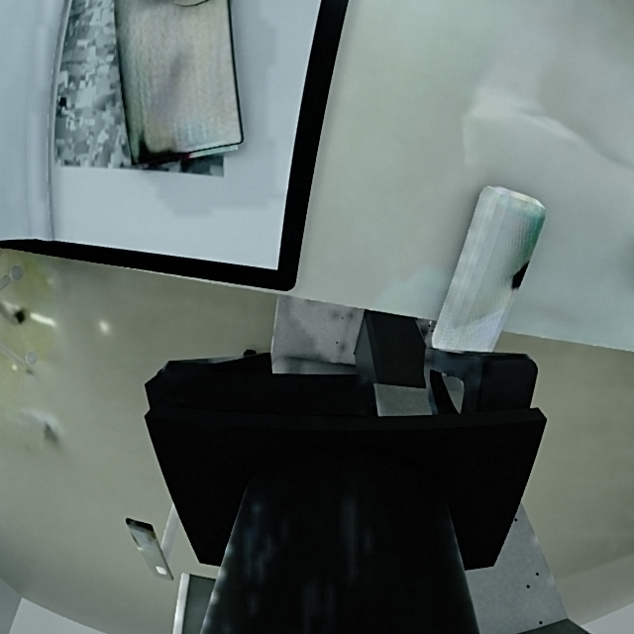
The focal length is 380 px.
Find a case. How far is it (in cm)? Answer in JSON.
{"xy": [509, 213], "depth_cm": 21.5}
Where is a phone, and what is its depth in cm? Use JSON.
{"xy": [154, 26], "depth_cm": 16.5}
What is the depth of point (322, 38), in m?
0.191
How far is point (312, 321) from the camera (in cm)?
82.2
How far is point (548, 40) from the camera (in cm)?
19.4
